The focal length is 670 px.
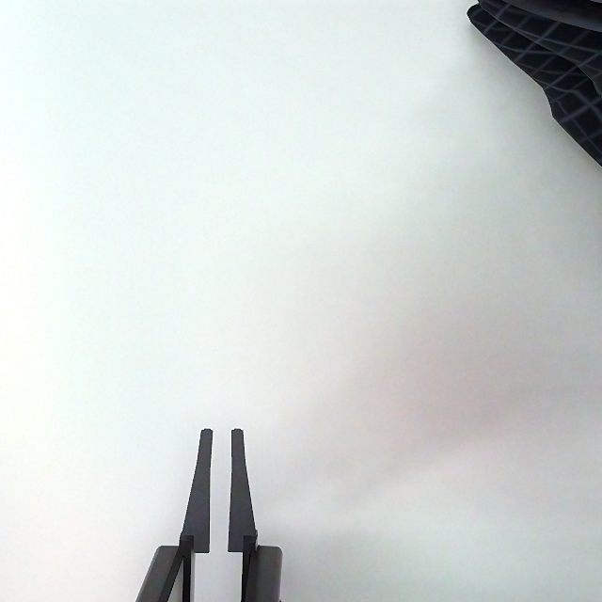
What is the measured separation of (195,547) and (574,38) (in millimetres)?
139

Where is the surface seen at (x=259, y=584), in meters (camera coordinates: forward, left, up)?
(0.133, 0.008, -0.056)

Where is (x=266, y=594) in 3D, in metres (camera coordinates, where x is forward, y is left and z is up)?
(0.129, 0.007, -0.056)

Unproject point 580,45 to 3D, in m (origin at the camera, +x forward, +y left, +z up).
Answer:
(0.146, -0.061, 0.055)

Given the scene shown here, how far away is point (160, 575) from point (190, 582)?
1.2 cm

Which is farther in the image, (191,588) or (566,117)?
(566,117)

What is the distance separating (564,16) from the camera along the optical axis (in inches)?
5.48

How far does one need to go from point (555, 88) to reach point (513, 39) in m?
0.02

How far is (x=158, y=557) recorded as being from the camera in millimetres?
145

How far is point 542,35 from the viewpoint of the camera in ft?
0.50

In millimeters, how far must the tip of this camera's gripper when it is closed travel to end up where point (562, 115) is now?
142

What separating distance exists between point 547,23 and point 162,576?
0.14 m

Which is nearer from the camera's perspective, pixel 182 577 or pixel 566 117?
pixel 182 577

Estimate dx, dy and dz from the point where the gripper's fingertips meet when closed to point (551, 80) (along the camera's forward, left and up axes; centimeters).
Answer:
(1.4, -8.2, 12.1)

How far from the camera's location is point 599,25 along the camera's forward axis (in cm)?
13.4

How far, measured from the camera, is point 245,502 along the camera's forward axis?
0.492 ft

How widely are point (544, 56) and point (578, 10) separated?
0.080ft

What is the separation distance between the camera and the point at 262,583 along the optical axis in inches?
5.27

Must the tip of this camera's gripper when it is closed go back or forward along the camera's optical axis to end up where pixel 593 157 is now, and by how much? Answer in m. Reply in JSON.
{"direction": "forward", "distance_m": 0.021}

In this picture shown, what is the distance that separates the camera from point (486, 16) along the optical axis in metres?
0.17

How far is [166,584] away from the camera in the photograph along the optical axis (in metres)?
0.13

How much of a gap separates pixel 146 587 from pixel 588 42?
14.5cm

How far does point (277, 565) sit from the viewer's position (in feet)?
0.47
